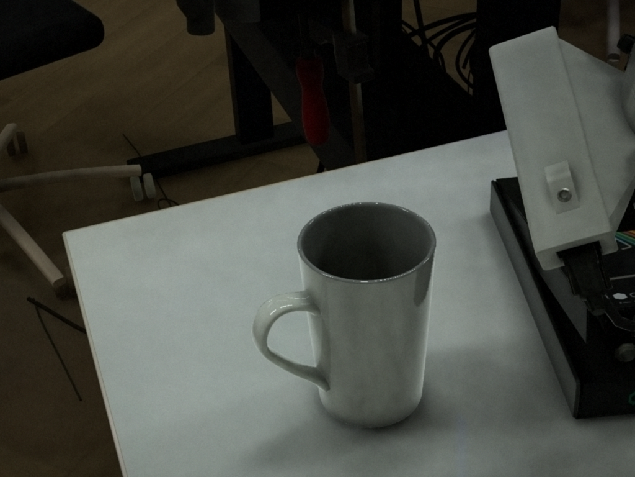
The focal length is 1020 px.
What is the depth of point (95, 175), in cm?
212.7
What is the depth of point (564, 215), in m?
0.483
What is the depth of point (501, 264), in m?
0.799
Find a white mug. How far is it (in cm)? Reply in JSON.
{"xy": [354, 336], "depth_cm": 61.3}
